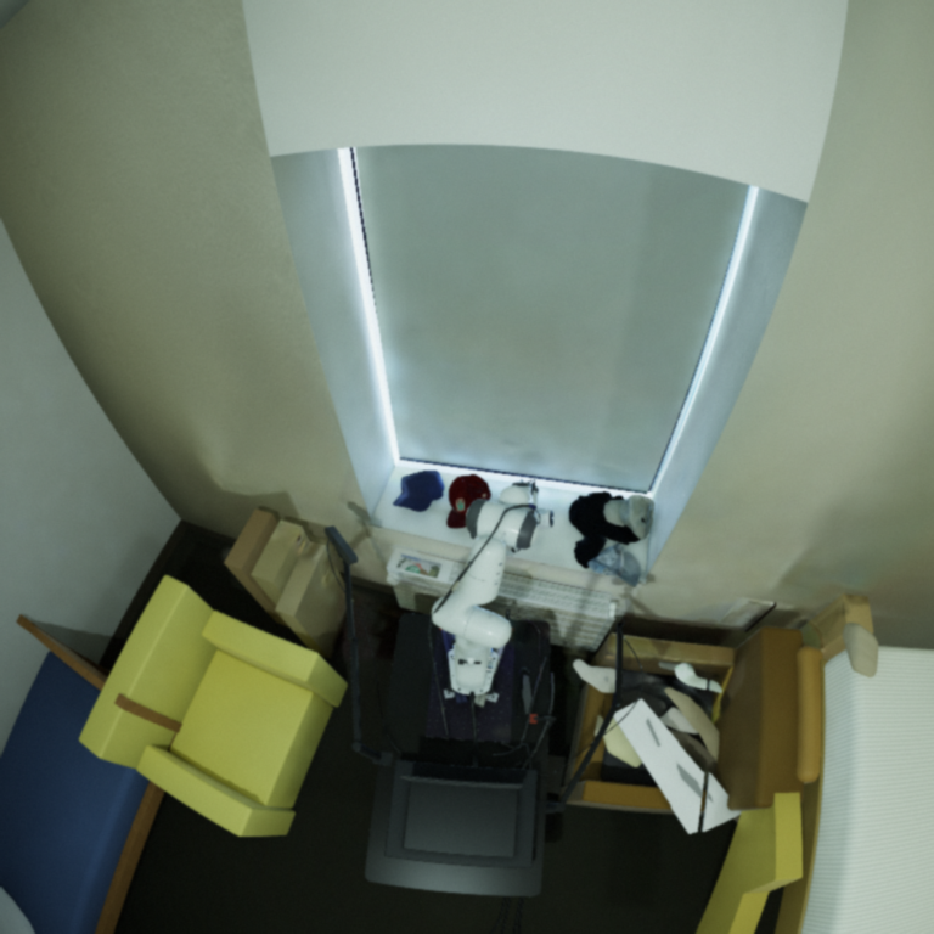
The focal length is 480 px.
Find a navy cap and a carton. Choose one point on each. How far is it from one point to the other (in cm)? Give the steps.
Navy cap: at (416, 495), depth ≈ 214.9 cm
Carton: at (277, 569), depth ≈ 207.9 cm
Difference in the image plane ≈ 73.4 cm
Depth difference = 214.9 - 207.9 = 7.0 cm
Total distance = sqrt(difference in the image plane^2 + depth difference^2) = sqrt(73.4^2 + 7.0^2) = 73.7 cm
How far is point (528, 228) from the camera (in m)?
1.352
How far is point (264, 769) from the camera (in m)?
1.744
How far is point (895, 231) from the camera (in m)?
0.652
